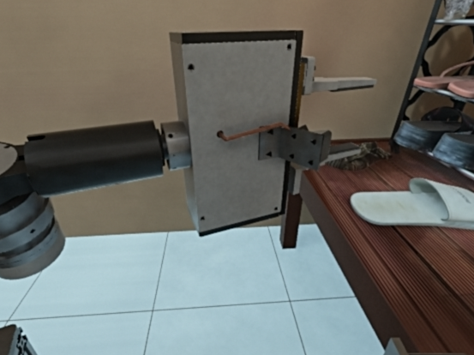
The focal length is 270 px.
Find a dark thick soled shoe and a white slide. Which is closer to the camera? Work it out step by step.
Dark thick soled shoe: at (457, 147), depth ≈ 57.6 cm
White slide: at (450, 206), depth ≈ 48.5 cm
Compare the depths: 48.5 < 57.6
Closer to the camera: white slide
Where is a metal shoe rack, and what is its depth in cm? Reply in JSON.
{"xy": [460, 102], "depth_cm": 74.0}
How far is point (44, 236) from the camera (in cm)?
19.9
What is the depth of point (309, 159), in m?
0.20
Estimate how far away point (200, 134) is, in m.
0.18
